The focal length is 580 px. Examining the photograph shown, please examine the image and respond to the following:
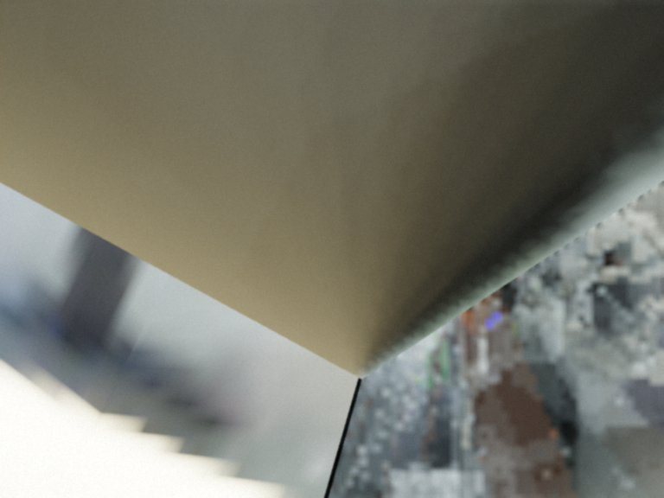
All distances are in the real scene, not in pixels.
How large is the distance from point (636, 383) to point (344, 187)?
41.68 inches

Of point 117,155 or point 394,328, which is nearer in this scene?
point 117,155

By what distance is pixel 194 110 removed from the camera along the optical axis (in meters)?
1.909

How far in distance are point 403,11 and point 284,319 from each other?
160.6cm

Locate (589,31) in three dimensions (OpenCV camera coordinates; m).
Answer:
(0.608, -0.514, 1.360)

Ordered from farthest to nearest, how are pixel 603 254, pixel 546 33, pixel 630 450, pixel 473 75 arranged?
pixel 603 254, pixel 473 75, pixel 546 33, pixel 630 450

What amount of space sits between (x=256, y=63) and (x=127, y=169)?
2.692ft

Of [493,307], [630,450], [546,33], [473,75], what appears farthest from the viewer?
[493,307]

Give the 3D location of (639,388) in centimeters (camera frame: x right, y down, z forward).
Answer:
(69.2, 31.4, 129.5)

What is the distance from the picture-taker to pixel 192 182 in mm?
2182

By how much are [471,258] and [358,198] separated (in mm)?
455

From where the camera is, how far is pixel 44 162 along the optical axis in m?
2.360

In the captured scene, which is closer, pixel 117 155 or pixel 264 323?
pixel 117 155

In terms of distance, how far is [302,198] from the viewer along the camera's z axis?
2067 mm

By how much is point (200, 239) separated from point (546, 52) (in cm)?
155.4

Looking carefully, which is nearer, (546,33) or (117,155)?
(546,33)

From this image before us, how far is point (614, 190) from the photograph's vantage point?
1.659 m

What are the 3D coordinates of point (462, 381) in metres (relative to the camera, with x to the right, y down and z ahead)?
(0.454, 0.463, 2.008)

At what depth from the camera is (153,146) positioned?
2.098 meters

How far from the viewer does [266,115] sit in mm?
1835

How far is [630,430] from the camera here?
125.7cm

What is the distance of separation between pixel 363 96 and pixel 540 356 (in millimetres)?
919

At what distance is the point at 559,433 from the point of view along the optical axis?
1.448 meters
